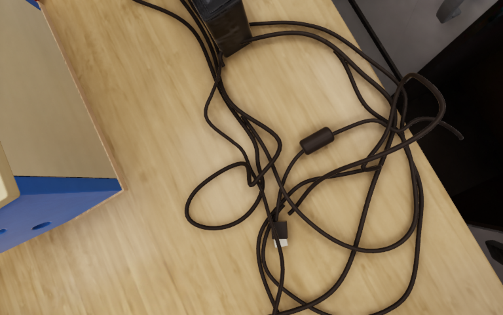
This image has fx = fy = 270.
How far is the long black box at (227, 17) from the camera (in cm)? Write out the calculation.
Real span: about 3.5 cm
Edges: (208, 29), (244, 8)
Span in pixels = sqrt((244 - 208)^2 + (29 - 8)^2) = 42 px
Depth = focal length * real span / span in pixels = 270 * 3.5 / 42 = 22.5 cm
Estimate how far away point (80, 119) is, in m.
0.272
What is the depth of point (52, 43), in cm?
29.8
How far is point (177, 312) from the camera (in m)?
0.265
